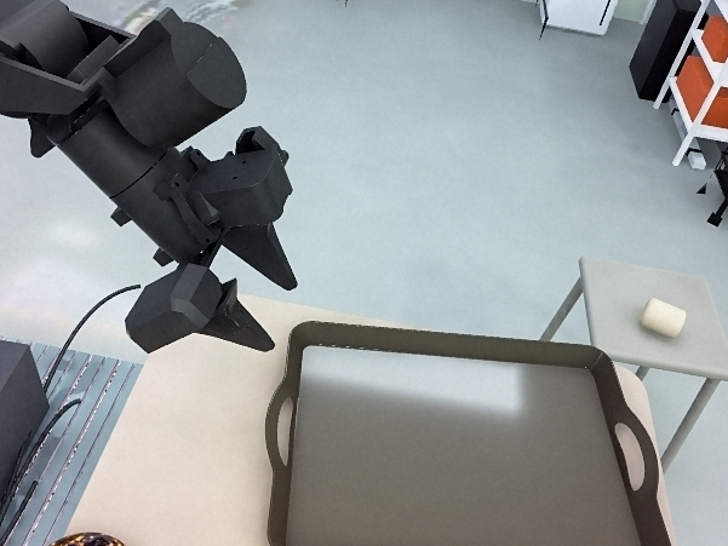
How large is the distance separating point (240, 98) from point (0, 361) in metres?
0.51

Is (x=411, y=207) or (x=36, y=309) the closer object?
(x=36, y=309)

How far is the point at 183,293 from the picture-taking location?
1.404 ft

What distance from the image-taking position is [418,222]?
2446mm

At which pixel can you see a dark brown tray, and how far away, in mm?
[372,396], 780 mm

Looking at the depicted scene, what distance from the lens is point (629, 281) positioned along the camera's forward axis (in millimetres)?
1654

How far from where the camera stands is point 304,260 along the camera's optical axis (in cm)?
223.2

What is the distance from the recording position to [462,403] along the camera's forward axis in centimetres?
78.9

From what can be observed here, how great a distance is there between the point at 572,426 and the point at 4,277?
70.81 inches

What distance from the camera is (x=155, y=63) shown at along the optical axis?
39.6 cm

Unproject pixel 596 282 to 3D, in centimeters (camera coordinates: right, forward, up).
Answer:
(55.5, 163.6, -2.3)

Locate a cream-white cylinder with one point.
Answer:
(660,323)

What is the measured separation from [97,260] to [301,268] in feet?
2.05

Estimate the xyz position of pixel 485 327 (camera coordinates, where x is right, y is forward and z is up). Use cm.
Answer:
(37.4, 212.0, -16.8)

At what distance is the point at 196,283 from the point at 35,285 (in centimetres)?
179.9

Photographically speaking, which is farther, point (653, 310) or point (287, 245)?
point (287, 245)

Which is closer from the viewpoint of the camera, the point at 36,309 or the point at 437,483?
the point at 437,483

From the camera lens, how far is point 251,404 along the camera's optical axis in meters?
0.76

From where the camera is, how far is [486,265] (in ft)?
7.63
